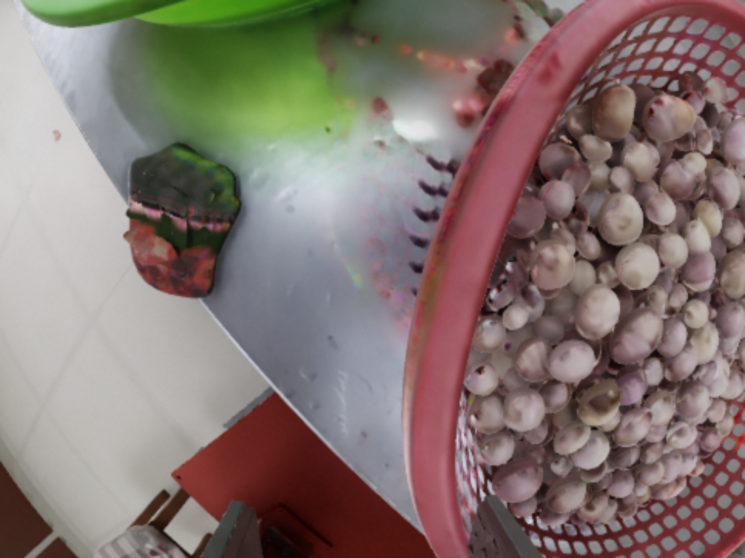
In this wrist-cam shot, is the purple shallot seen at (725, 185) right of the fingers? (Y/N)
Y.
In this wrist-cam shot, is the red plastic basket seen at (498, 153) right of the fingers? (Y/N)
Y.
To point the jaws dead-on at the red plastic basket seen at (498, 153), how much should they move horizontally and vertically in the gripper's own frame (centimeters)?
Right 3.6 centimeters, up 10.0 centimeters.
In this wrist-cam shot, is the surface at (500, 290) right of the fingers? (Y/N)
Y.
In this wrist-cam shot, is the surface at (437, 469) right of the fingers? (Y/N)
Y.
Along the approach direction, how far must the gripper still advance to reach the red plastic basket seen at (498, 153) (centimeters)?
1.4 centimeters.
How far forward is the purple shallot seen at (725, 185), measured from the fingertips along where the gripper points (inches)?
1.1 inches.
